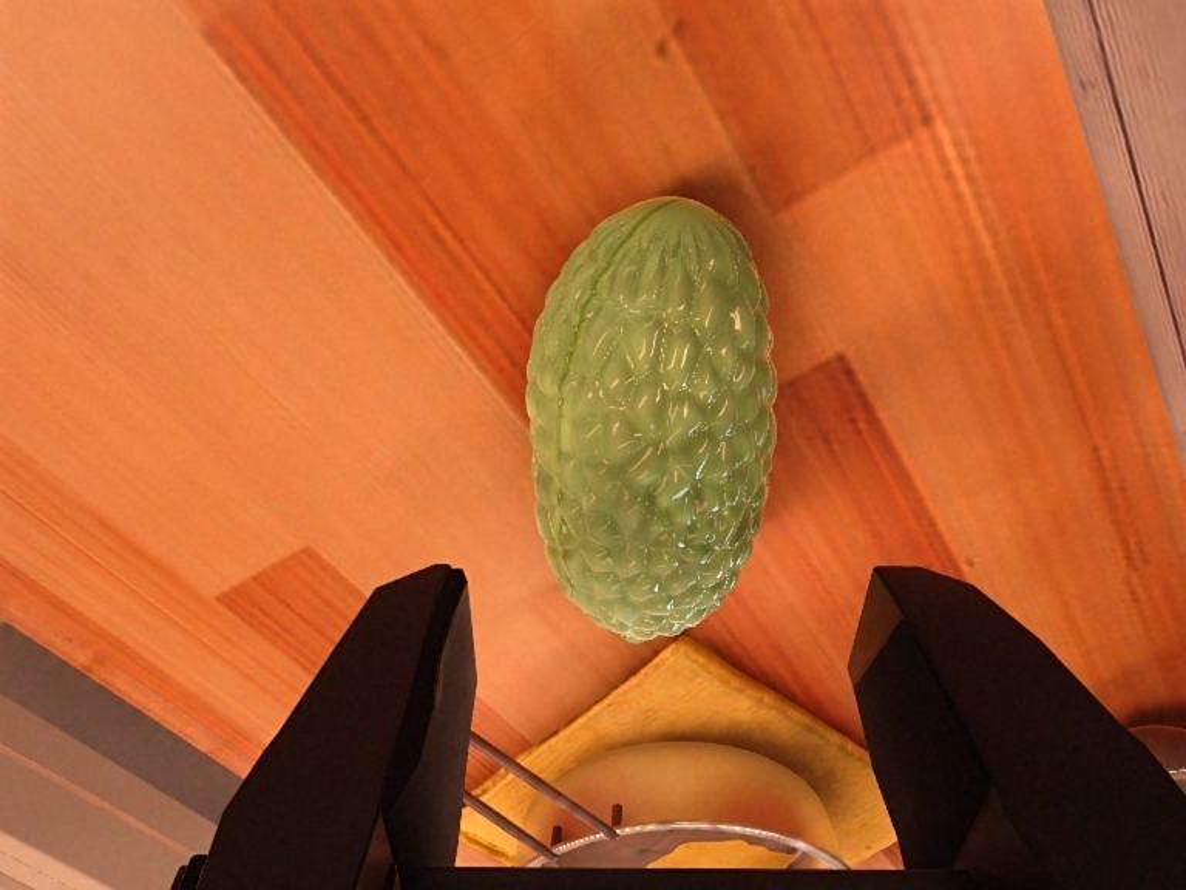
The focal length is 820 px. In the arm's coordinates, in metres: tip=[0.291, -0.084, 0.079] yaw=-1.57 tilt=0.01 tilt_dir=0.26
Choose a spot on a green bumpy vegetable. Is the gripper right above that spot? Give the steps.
Green bumpy vegetable: pixel (677, 294)
Going straight down, the gripper lands at: (657, 528)
Offset right in the image ≈ 0.001 m
Offset up in the image ≈ 0.036 m
Image right, in the arm's axes = (cos(yaw), sin(yaw)) = (cos(-1.57), sin(-1.57)) = (0.001, -1.000)
Image up, in the arm's axes = (-sin(yaw), cos(yaw)) = (1.000, 0.001)
Move = offset right × image right + offset up × image up = 0.001 × (0.001, -1.000) + 0.036 × (1.000, 0.001) = (0.036, -0.001) m
Goal = tip + move = (0.291, -0.084) + (0.036, -0.001) = (0.327, -0.085) m
Length of the move = √(0.036² + (-0.001)²) = 0.036 m
Lined up (within 0.02 m)? 0.036 ≥ 0.02, so no
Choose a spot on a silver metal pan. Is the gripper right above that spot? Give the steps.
Silver metal pan: pixel (720, 798)
Going straight down, the gripper lands at: (657, 528)
Offset right in the image ≈ 0.021 m
Offset up in the image ≈ -0.098 m
Image right, in the arm's axes = (cos(yaw), sin(yaw)) = (cos(-1.57), sin(-1.57)) = (0.001, -1.000)
Image up, in the arm's axes = (-sin(yaw), cos(yaw)) = (1.000, 0.001)
Move = offset right × image right + offset up × image up = 0.021 × (0.001, -1.000) + (-0.098) × (1.000, 0.001) = (-0.098, -0.021) m
Goal = tip + move = (0.291, -0.084) + (-0.098, -0.021) = (0.193, -0.105) m
Length of the move = √((-0.098)² + (-0.021)²) = 0.100 m
Lined up (within 0.02 m)? 0.100 ≥ 0.02, so no
